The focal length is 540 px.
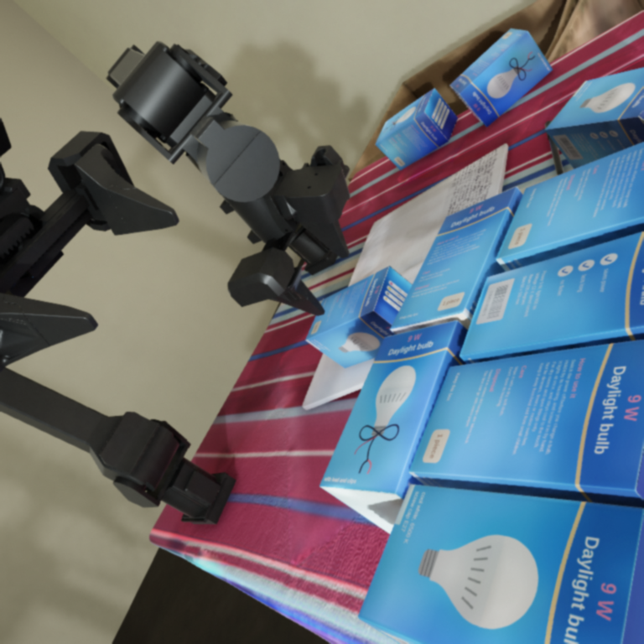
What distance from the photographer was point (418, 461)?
0.890ft

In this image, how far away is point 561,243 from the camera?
29.6 cm

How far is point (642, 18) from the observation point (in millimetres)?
671

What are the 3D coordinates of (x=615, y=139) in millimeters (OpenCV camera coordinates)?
(261, -162, 477)

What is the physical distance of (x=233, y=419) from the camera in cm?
82.2

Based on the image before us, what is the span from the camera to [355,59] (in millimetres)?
2215

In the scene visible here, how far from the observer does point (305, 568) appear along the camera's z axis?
0.492 m

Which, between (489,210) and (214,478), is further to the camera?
(214,478)

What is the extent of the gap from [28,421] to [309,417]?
0.324 metres

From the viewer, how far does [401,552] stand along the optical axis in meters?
0.243

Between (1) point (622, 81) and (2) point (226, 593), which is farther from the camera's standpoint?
(2) point (226, 593)

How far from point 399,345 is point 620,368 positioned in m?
0.150

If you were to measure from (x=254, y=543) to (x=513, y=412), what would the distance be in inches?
16.42

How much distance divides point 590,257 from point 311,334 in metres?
0.385

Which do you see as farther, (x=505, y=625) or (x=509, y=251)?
(x=509, y=251)

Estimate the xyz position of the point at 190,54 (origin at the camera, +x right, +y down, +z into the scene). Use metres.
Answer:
(-0.110, -0.224, 0.449)

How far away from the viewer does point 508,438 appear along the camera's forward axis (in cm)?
23.8
